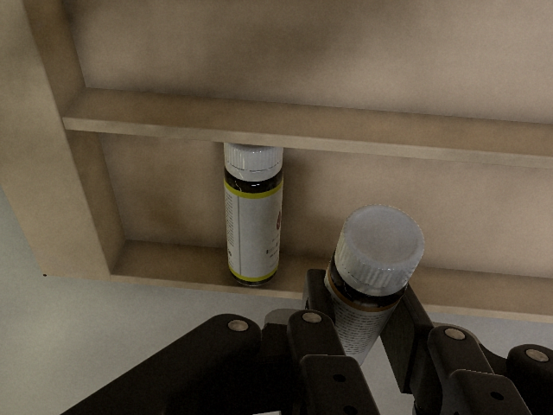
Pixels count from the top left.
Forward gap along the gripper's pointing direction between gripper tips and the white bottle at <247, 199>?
2.5 centimeters from the fingertips.

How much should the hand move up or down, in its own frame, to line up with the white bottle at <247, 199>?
Shift 2.9 centimeters up.

